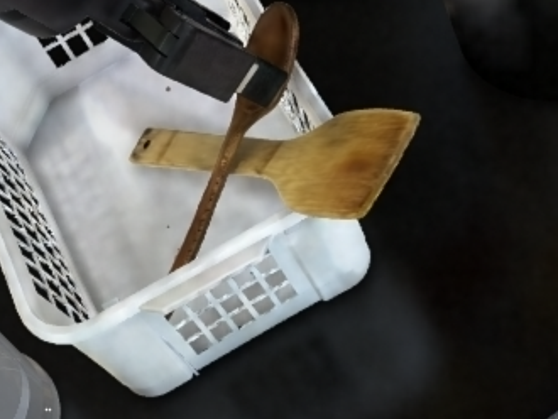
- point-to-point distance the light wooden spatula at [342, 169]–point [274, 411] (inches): 6.9
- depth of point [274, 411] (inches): 34.0
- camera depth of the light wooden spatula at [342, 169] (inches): 29.7
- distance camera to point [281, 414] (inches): 33.9
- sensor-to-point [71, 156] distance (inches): 39.5
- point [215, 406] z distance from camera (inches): 34.5
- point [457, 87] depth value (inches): 37.1
